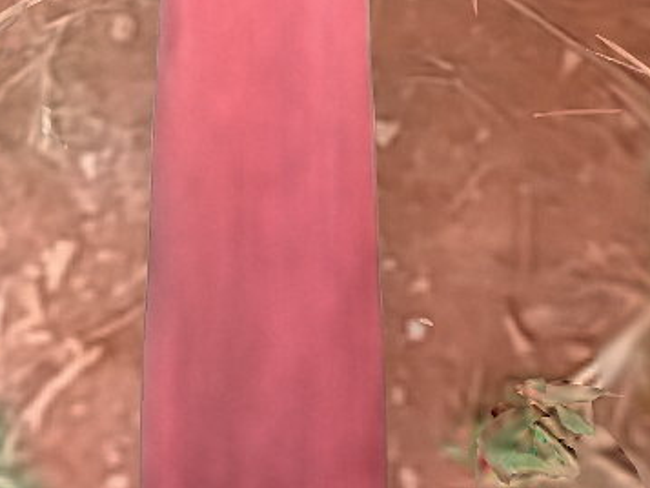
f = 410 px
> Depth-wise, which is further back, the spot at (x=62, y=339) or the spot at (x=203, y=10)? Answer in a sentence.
Of the spot at (x=62, y=339) and the spot at (x=203, y=10), the more remote from the camera is the spot at (x=62, y=339).
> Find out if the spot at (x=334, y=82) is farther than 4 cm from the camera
Yes.
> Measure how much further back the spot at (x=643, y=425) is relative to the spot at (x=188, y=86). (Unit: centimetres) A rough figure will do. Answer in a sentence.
Compared with the spot at (x=188, y=86), the spot at (x=643, y=425) is farther from the lens by 8 cm.
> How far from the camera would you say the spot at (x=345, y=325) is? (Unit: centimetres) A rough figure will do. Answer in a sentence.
From where the picture was taken, the spot at (x=345, y=325) is about 7 cm away.
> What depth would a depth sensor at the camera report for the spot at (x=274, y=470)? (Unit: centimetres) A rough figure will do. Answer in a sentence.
The distance from the camera to the spot at (x=274, y=470) is 6 cm.
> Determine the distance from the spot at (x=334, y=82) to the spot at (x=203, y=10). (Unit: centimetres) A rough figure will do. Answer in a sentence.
From the spot at (x=334, y=82) to the spot at (x=203, y=10) it is 3 cm.
